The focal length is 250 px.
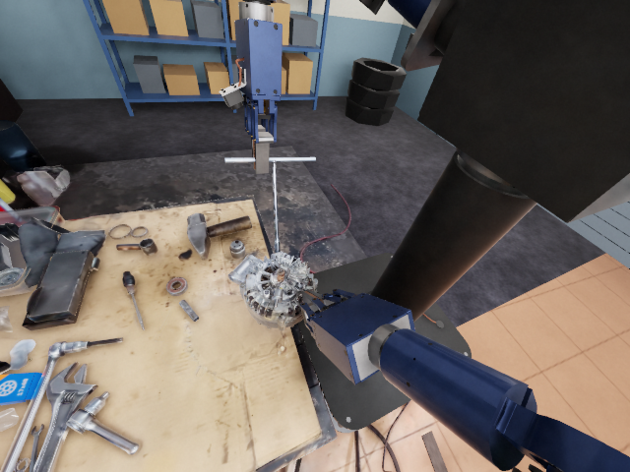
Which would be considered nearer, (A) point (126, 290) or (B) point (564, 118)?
(B) point (564, 118)

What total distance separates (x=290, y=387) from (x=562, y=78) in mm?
566

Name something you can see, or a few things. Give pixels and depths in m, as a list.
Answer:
- dark rectangular block [57, 285]: 0.444 m
- silver adjustable wrench [59, 409]: 0.365 m
- screwdriver [129, 278]: 0.507 m
- silver ratchet handle [85, 418]: 0.351 m
- grey rag [42, 249]: 0.485 m
- grey alternator housing [277, 285]: 0.421 m

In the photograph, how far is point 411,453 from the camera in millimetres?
927

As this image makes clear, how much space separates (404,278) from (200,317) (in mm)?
471

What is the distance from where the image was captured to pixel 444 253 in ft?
1.642

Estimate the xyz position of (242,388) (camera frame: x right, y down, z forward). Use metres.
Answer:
(-0.123, 0.261, 0.418)

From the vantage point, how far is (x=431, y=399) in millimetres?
161

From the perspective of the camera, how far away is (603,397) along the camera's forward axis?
116.9 cm

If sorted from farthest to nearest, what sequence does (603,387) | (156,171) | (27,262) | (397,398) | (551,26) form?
(156,171), (603,387), (397,398), (27,262), (551,26)

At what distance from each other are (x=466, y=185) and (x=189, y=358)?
0.568m

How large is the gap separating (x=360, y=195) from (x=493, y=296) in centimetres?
111.4

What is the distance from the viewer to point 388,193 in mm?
2058

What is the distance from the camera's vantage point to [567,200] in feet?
0.960

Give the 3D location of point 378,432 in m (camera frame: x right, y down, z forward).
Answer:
(0.245, 0.757, 0.946)

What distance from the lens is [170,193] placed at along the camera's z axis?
1692 millimetres

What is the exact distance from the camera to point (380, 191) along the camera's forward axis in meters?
2.061

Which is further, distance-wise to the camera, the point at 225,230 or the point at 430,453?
the point at 430,453
